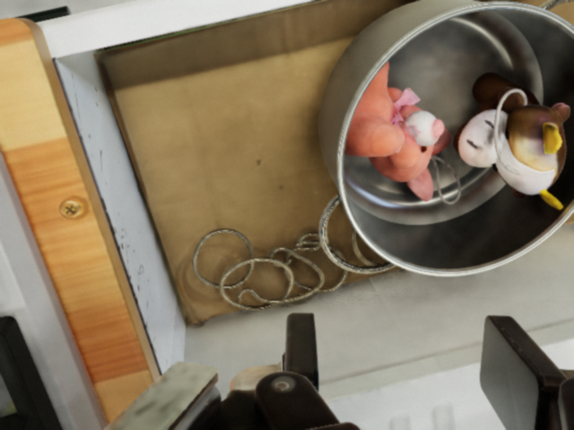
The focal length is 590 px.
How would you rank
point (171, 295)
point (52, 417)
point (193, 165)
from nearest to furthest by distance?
point (52, 417) → point (193, 165) → point (171, 295)

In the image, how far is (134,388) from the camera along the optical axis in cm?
22.3

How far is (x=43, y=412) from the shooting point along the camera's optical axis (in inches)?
7.76

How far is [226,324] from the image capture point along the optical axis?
1.039 ft

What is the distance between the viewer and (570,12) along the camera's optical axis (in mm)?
290

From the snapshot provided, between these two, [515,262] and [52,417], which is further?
[515,262]

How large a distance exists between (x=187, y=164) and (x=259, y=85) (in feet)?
0.166

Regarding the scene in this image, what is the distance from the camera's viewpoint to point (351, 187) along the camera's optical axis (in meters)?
0.305

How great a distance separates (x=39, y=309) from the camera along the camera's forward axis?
0.644ft

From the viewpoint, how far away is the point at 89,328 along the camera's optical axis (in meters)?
0.213

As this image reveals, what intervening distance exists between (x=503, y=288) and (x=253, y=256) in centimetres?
12.7

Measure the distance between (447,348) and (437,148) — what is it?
3.93 inches

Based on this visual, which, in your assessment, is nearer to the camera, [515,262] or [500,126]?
[500,126]

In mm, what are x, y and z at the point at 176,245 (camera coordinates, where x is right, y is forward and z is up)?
(-57, 303, -16)

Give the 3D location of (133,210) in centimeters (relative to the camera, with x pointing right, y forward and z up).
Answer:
(-6.7, 26.0, 0.2)

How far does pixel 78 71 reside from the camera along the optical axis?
22.2cm

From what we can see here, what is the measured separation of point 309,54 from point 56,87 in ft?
0.408
